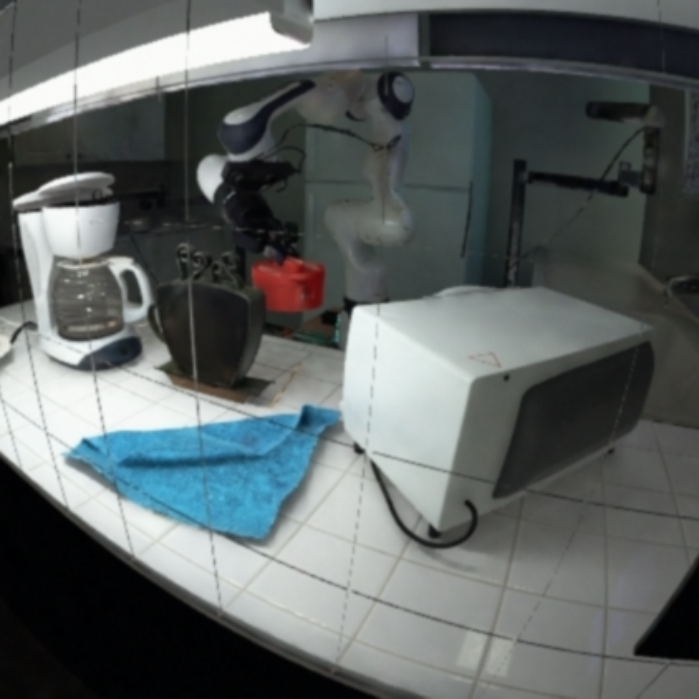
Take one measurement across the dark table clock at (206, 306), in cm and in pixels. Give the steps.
Real span ≈ 23.7 cm
Opposite edges: (201, 251), (215, 397)
Apparent span = √((215 − 201)² + (397 − 251)²) = 147 px
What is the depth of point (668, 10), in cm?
24.7
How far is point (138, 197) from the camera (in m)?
1.373
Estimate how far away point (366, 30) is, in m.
0.440
